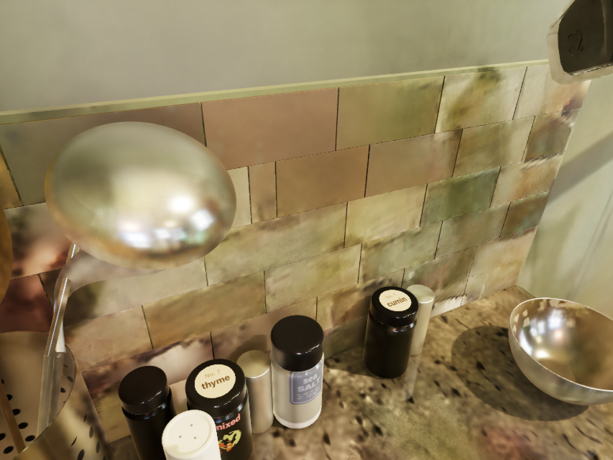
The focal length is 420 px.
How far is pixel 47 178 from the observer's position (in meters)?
0.18

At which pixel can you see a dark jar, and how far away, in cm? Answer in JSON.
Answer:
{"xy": [397, 320], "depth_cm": 39.3}

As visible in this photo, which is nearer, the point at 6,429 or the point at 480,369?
the point at 6,429

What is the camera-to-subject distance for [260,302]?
375mm

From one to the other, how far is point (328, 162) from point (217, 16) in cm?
13.1

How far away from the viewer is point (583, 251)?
0.65m

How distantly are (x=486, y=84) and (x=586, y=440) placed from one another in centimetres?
33.8

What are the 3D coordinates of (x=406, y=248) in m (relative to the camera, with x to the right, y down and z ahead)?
(0.103, 0.019, 0.431)

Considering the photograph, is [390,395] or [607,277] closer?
[390,395]

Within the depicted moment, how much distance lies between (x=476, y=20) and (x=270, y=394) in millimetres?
365

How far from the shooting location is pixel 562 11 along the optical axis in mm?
133

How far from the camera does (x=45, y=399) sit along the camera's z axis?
24.1 centimetres

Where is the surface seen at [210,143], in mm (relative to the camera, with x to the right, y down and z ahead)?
(-66, -59, 283)

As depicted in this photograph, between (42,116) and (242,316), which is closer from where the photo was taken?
(42,116)

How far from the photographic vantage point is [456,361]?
460 mm

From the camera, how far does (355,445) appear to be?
1.233ft

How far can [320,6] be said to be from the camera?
282 mm

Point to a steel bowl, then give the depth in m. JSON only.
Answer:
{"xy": [567, 344], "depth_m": 0.464}

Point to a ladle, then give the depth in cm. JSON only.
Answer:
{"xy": [107, 190], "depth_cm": 17.3}

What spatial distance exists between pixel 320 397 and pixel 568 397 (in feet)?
0.75
